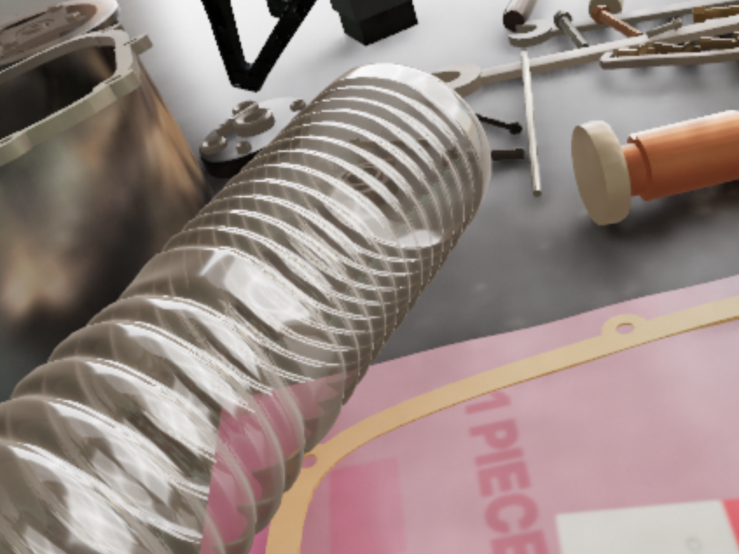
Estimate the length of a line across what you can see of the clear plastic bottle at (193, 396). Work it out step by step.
Physical span ≈ 7.1 cm
Edges: (106, 305), (285, 492)
Span in the image = √((285 - 106)² + (492 - 305)²) = 259 px
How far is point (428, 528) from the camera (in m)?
0.271
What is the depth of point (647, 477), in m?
0.266
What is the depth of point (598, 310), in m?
0.332
